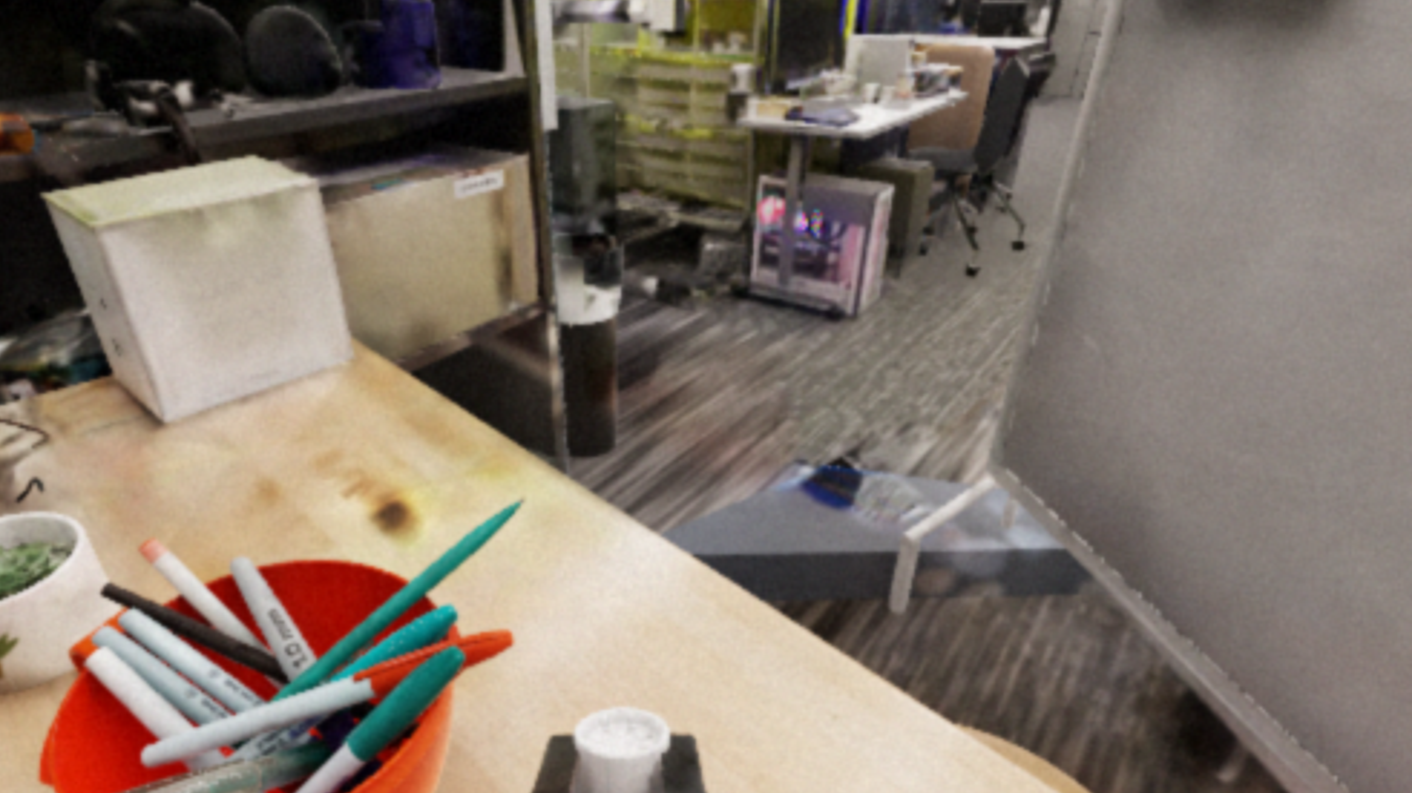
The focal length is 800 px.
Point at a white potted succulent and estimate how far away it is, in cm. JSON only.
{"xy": [41, 590], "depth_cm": 38.1}
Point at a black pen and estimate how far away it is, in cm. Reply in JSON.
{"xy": [231, 653], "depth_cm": 32.2}
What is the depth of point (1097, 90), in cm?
144.1
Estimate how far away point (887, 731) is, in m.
0.375
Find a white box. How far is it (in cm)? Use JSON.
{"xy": [266, 311], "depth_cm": 64.0}
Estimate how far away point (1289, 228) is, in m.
1.131
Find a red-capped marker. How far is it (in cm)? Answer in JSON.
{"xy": [320, 705], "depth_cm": 28.8}
